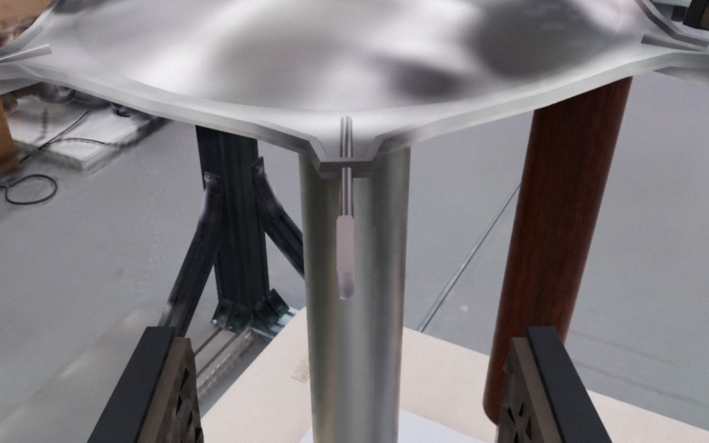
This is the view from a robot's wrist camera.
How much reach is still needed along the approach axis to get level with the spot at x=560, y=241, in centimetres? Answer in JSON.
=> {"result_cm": 5.2}
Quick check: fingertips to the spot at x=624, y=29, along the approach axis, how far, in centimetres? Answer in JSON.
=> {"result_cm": 1.3}
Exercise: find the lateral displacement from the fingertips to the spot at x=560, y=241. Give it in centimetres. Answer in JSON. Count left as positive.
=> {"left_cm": -4.3}
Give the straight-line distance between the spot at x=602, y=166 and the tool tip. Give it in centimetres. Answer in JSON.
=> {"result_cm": 7.2}
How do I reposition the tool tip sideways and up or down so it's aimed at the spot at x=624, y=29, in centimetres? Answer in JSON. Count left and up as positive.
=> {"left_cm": -3.5, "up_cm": 5.1}
